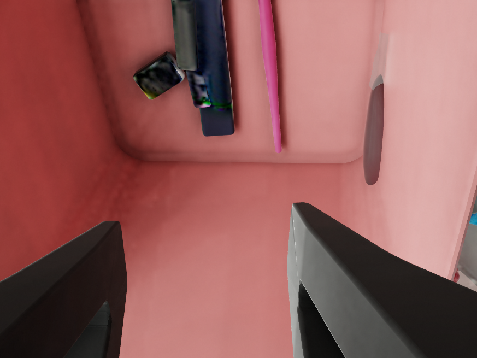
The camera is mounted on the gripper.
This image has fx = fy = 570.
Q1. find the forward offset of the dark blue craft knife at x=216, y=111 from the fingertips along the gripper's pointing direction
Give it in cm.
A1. 14.0 cm

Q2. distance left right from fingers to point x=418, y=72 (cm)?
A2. right by 5.6 cm

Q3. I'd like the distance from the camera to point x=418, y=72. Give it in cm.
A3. 15.6 cm

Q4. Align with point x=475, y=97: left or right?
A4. right

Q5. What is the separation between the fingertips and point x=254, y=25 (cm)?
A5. 13.8 cm

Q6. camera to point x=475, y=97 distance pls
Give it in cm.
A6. 11.2 cm

